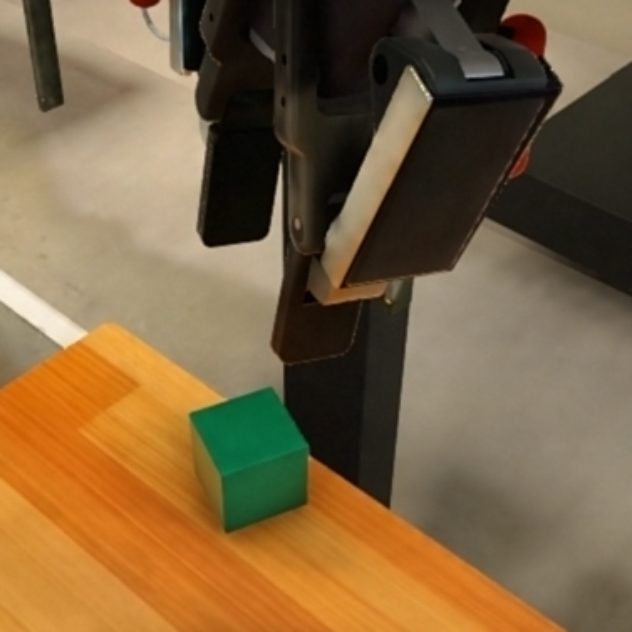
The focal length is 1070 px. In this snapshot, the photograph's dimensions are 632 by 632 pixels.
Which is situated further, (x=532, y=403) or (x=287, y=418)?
(x=532, y=403)

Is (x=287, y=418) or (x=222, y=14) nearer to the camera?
(x=222, y=14)

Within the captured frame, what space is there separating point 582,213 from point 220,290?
1.452 ft

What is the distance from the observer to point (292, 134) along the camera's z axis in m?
0.239

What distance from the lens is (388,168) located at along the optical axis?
210 millimetres

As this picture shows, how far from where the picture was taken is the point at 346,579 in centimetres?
32.8

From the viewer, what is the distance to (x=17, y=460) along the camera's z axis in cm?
36.2

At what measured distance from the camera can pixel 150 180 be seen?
1.498m

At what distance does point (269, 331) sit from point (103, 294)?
215 millimetres

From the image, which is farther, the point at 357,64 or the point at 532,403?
the point at 532,403

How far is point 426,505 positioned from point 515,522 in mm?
90

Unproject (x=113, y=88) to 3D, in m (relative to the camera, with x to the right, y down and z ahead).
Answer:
(-0.317, -0.356, 1.684)

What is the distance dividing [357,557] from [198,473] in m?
0.060

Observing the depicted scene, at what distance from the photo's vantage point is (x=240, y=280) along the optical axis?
1338 mm

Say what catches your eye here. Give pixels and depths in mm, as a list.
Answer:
- green block (257, 483): 330 mm

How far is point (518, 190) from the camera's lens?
1.277 metres

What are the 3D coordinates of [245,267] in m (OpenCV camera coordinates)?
(-0.089, -0.061, 1.358)

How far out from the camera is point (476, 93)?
199mm
